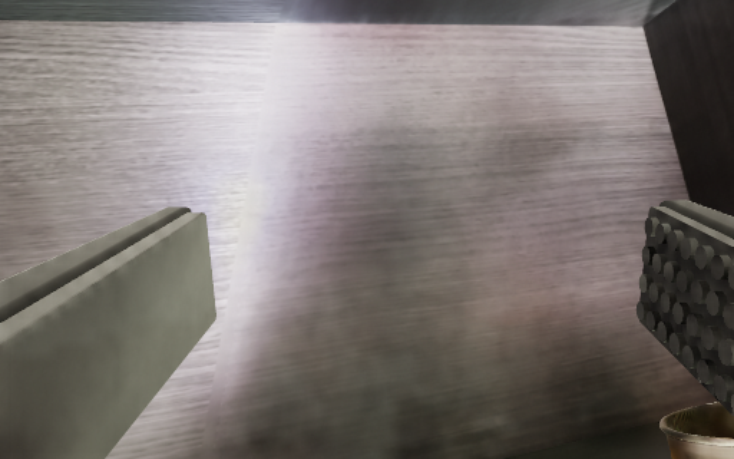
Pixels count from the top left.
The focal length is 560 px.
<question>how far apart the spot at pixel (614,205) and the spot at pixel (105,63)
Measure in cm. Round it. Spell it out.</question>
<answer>Thirty-nine centimetres</answer>
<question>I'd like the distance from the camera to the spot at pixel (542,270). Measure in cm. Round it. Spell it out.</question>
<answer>Forty-one centimetres</answer>
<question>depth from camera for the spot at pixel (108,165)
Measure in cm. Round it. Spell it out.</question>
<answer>Thirty-five centimetres</answer>
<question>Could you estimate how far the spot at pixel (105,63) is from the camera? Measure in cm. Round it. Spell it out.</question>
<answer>Thirty-six centimetres</answer>
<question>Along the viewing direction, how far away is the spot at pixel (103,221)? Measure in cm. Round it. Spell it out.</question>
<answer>Thirty-four centimetres</answer>
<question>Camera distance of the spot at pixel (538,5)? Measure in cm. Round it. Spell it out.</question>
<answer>Forty-three centimetres</answer>
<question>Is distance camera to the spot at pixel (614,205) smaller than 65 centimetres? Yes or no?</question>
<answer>Yes</answer>
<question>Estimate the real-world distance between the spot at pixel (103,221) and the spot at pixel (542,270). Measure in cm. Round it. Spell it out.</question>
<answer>Thirty centimetres</answer>
